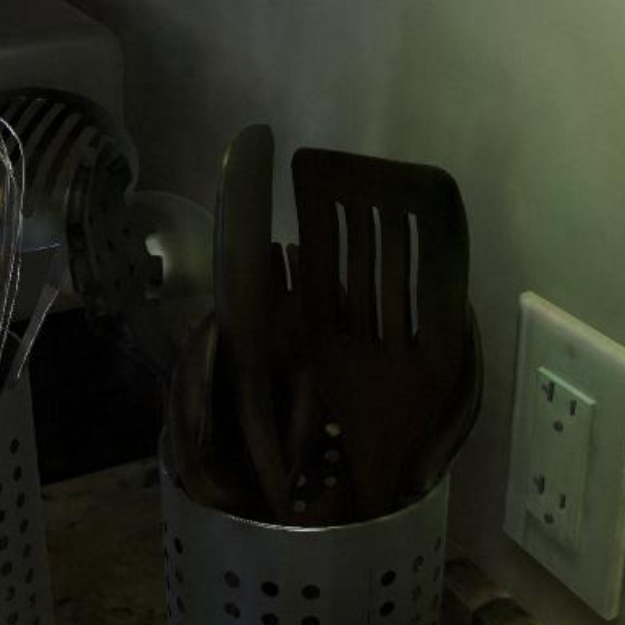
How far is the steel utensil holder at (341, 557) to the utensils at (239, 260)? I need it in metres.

Around 0.120 metres.

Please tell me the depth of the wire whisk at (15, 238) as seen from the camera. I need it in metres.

Around 0.595 metres.

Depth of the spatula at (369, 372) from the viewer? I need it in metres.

Around 0.494 metres.

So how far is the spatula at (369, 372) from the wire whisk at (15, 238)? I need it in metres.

Around 0.204 metres.

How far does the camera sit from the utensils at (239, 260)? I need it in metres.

Around 0.478 metres.

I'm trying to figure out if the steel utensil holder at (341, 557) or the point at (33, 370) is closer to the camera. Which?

The steel utensil holder at (341, 557).

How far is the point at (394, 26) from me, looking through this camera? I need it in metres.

Around 0.538 metres.

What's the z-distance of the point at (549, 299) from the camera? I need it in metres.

Around 0.480 metres.

